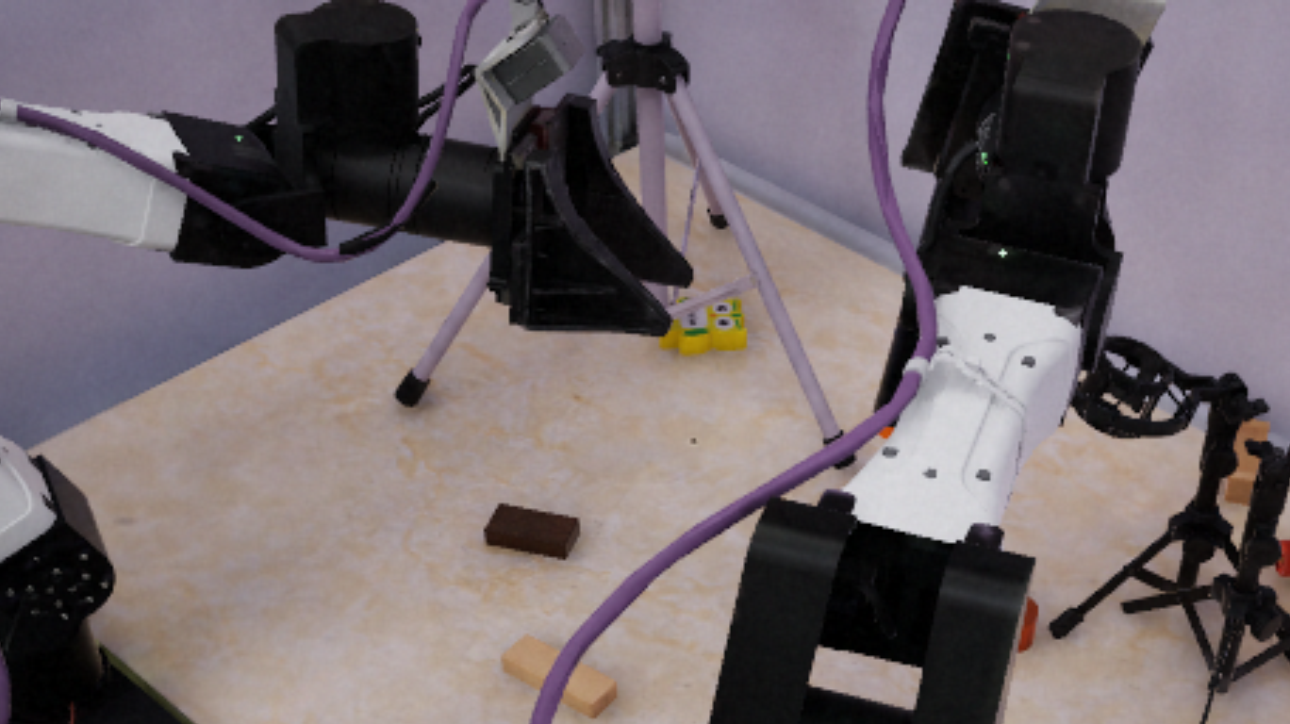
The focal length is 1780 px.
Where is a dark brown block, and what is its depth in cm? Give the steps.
Position in the image: (561, 527)
Edge pixels: (489, 522), (577, 540)
Size in pixels = √((577 − 489)² + (540 − 522)²) = 90 px
Physical size ≈ 6.3 cm
Distance from the camera = focal length × physical size ÷ size in pixels = 1780 × 6.3 ÷ 90 = 124.6 cm
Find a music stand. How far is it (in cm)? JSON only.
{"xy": [637, 60], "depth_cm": 125.6}
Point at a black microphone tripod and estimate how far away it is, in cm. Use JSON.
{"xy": [1232, 394], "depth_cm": 112.6}
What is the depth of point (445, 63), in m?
1.547
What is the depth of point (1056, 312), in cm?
72.2
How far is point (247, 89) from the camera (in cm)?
139.9
